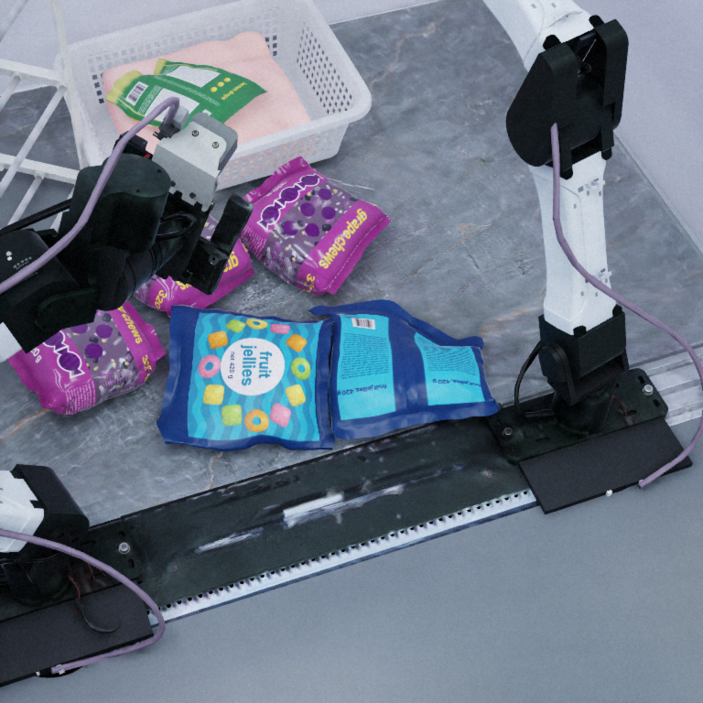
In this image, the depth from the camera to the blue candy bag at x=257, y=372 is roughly 1.47 metres.
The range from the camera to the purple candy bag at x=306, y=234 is 1.59 metres.
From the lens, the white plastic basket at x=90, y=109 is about 1.78 metres away.
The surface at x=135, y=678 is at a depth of 1.30 metres.
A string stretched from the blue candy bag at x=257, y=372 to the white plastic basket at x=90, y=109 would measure 0.53 metres.
